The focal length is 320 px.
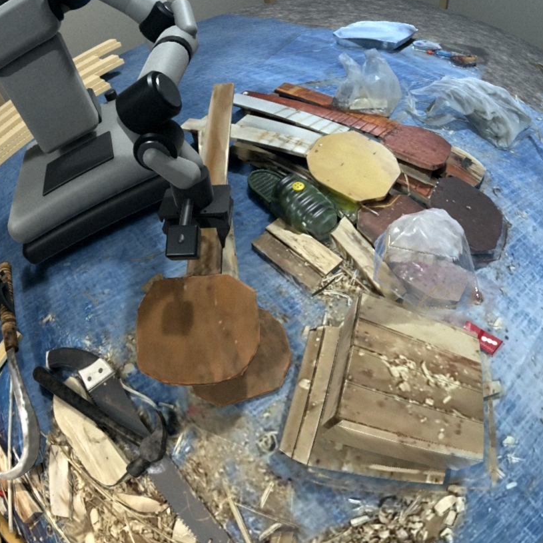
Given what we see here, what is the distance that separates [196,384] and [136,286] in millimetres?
351

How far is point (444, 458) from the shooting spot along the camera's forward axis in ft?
1.157

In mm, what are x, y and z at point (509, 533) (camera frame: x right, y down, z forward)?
(448, 468, 330)

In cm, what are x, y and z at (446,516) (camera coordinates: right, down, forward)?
(29.9, 39.9, 36.8)

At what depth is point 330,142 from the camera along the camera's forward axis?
72.3 cm

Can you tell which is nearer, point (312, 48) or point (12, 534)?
point (12, 534)

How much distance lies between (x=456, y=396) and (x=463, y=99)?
3.220ft

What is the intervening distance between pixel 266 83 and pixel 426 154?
0.773 m

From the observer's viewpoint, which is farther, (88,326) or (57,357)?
(88,326)

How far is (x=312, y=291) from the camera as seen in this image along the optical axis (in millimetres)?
623

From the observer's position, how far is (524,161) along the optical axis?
83.5 cm

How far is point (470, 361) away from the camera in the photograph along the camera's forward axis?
0.458m

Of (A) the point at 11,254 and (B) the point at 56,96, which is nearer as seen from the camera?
(B) the point at 56,96

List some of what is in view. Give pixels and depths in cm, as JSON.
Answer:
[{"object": "green slipper", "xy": [270, 190], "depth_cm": 76.9}, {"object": "clear plastic bag", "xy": [440, 279], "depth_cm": 46.6}, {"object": "hand saw", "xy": [210, 529], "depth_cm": 39.8}]

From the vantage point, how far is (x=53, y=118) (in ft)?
1.933

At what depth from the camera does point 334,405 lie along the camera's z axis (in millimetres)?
377

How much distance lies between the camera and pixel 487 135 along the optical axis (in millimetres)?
875

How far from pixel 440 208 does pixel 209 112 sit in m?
0.565
